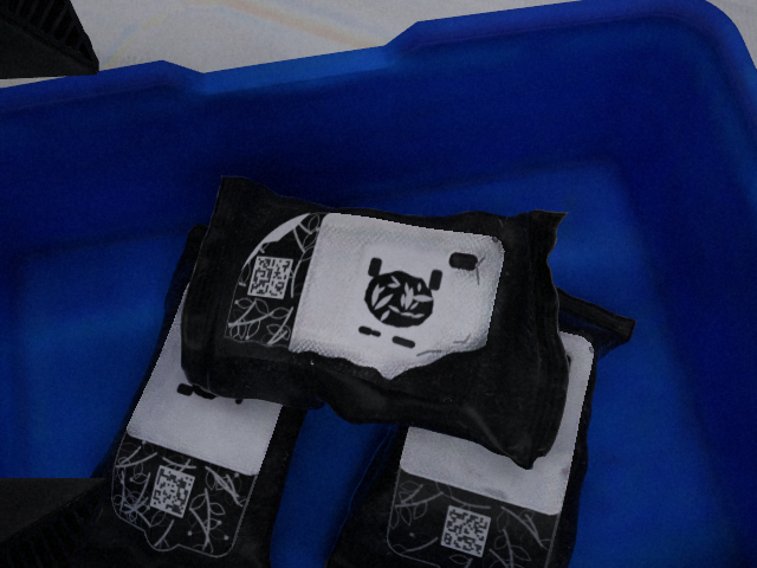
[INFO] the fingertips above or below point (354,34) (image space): Below.
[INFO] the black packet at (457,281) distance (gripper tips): 119 mm.
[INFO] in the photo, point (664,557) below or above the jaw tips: Below.
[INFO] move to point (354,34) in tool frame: 38 mm right, 117 mm up, 196 mm forward.
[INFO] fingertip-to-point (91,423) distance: 143 mm.
